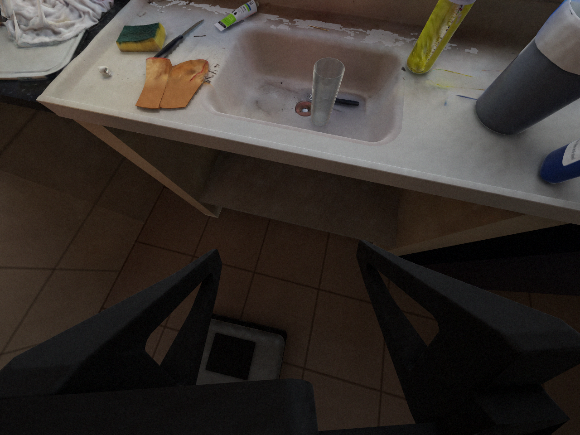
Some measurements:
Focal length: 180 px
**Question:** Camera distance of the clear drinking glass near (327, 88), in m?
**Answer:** ~0.41m

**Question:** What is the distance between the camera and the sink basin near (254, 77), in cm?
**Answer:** ~58cm

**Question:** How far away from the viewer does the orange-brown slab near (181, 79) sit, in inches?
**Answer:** ~17in

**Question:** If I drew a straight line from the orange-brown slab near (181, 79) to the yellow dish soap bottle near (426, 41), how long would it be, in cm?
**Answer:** ~56cm

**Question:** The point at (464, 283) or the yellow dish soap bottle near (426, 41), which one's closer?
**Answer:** The point at (464, 283)

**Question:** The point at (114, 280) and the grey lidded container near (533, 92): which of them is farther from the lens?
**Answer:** The point at (114, 280)

